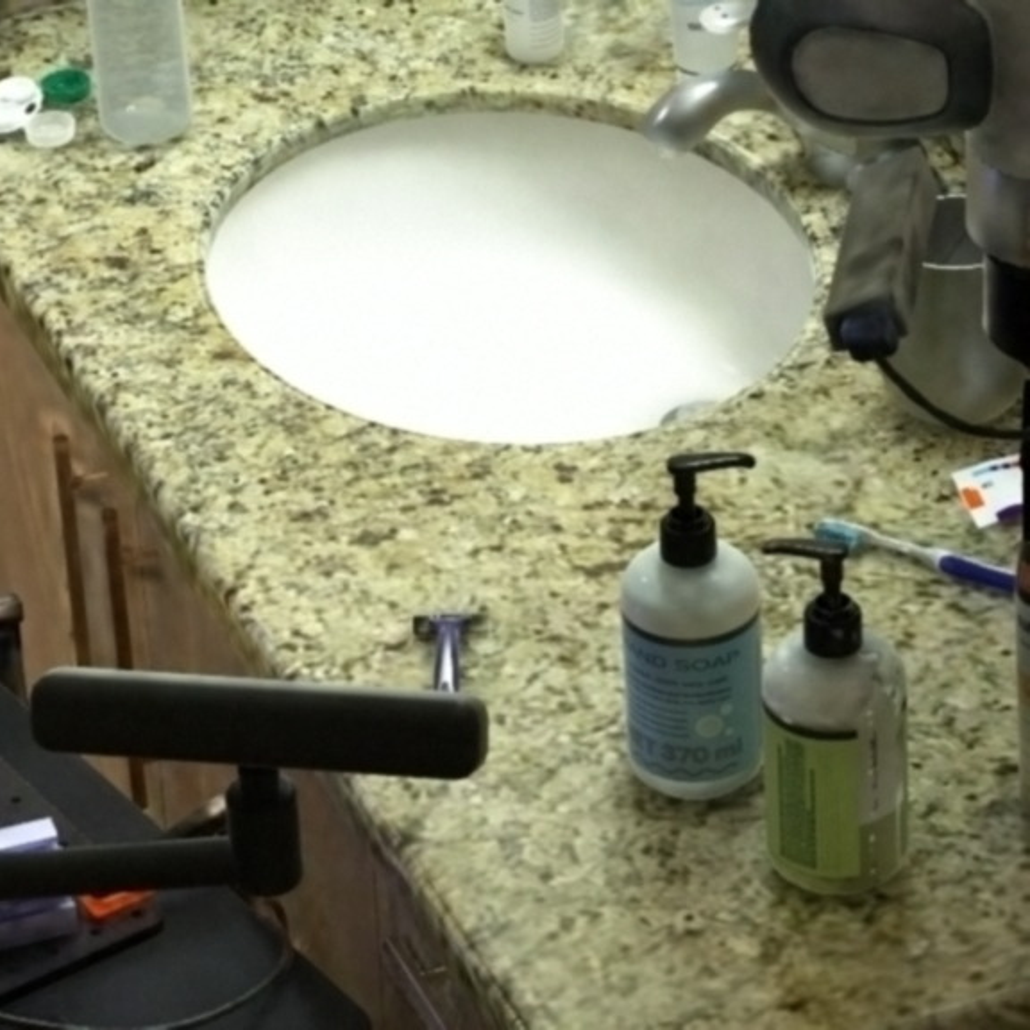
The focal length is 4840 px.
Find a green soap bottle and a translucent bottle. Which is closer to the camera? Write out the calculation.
Green soap bottle: at (827, 784), depth ≈ 227.6 cm
Translucent bottle: at (149, 52), depth ≈ 296.8 cm
Comparison: 227.6 < 296.8
Closer to the camera: green soap bottle
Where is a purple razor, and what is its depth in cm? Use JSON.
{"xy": [471, 623], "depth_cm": 253.1}
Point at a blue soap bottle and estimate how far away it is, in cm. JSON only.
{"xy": [691, 685], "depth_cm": 234.8}
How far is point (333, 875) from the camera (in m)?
2.647
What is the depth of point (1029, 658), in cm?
230.1
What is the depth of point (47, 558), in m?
3.139
